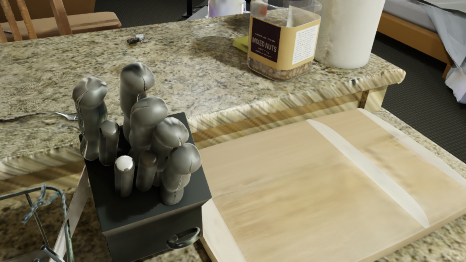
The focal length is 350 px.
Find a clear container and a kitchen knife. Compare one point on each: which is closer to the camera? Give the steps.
Clear container: at (279, 50), depth ≈ 69.1 cm
Kitchen knife: at (172, 182), depth ≈ 33.7 cm
Comparison: 33.7 < 69.1
Closer to the camera: kitchen knife
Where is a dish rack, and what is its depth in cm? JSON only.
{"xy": [50, 253], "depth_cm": 32.5}
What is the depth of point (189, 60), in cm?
80.6
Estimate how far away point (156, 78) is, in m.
0.729
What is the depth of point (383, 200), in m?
0.596
